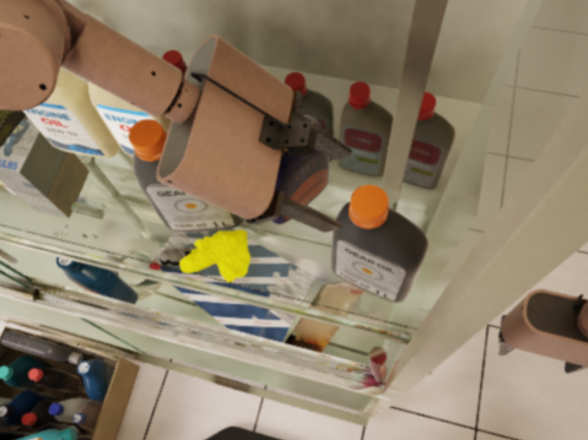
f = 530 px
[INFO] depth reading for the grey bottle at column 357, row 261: 69.1 centimeters
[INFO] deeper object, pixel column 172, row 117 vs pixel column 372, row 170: pixel column 372, row 170
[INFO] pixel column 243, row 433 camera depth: 152.0 centimeters
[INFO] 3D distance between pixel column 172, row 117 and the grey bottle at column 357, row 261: 33.0 centimeters
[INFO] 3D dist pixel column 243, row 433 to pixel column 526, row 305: 112.6 centimeters
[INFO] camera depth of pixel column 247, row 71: 49.4 centimeters
